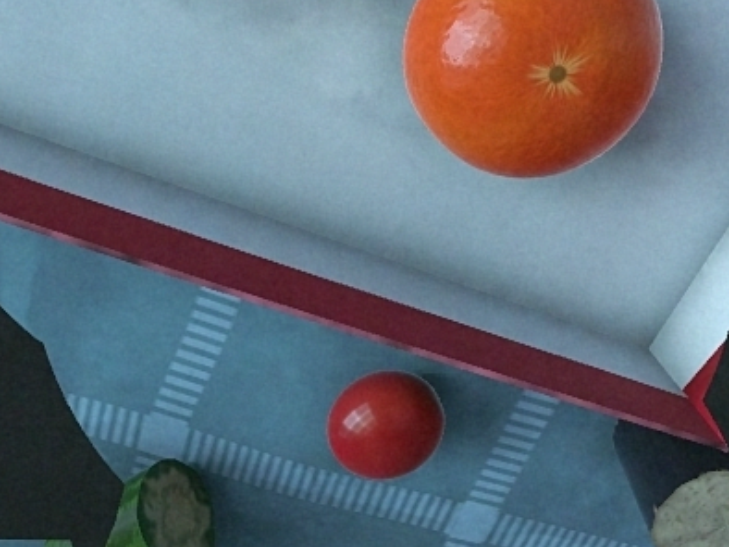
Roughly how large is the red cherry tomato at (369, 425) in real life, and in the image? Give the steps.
Real size: about 2.7 cm
Edges: (327, 425), (443, 425)
Size in pixels = 443 - 327 = 116 px
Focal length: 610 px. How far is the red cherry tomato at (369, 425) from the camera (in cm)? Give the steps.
Depth = focal length * real size / size in pixels = 610 * 2.7 / 116 = 14.2 cm
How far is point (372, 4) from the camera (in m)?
0.123
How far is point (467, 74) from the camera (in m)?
0.094
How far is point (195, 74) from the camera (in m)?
0.129
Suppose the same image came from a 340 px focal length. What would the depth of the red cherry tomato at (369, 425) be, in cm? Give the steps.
Depth = focal length * real size / size in pixels = 340 * 2.7 / 116 = 7.9 cm
